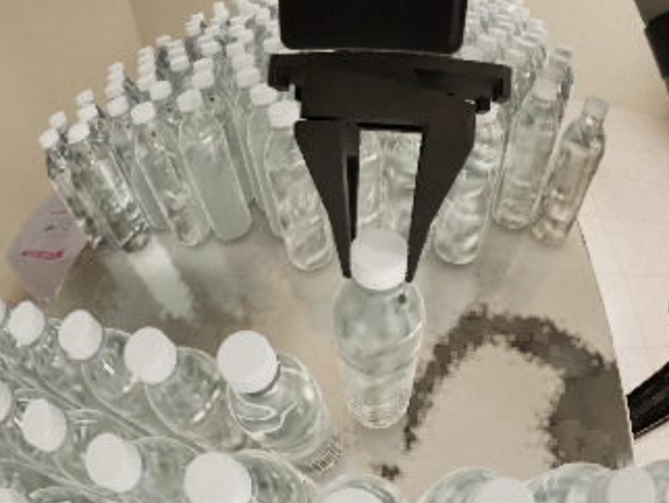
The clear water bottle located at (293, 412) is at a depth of 0.198m.
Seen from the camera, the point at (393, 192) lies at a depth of 0.388m.
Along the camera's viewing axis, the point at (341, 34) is 0.074m out.
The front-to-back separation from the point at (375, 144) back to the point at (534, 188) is 0.078m.
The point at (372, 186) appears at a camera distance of 0.378m.
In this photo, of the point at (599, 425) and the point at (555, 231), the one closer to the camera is the point at (599, 425).
